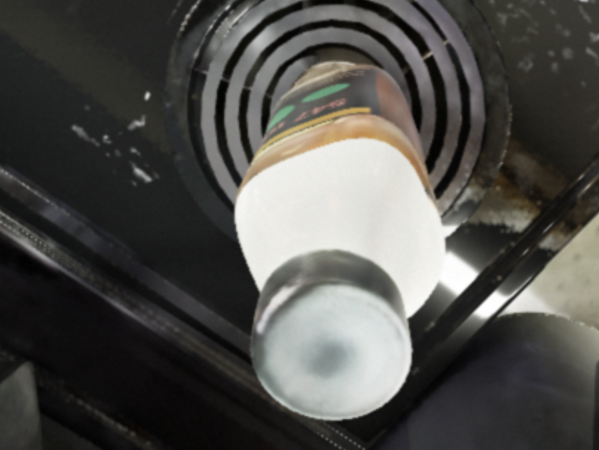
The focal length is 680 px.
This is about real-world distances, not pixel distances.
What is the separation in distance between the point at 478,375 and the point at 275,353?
0.888 ft

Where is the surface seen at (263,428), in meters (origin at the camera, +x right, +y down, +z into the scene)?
(-0.020, 0.118, 0.398)

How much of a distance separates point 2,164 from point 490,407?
0.300m

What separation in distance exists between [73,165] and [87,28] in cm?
7.6

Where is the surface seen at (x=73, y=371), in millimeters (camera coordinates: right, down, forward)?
(-110, 71, 341)

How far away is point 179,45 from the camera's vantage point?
35.7 cm

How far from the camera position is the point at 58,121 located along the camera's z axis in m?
0.380

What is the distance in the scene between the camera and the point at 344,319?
15.0 centimetres

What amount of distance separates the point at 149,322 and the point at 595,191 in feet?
0.863

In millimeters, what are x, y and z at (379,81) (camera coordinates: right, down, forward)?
(36, -64, 300)

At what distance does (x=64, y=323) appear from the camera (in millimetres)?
363

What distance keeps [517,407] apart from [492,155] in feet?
0.445

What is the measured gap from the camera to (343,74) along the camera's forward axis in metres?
0.315

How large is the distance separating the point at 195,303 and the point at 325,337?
262 mm

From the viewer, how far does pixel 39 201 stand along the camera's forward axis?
0.390 meters

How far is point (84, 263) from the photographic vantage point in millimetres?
401

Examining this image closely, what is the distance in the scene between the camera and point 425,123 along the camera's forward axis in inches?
13.78

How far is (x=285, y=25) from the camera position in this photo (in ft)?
1.114
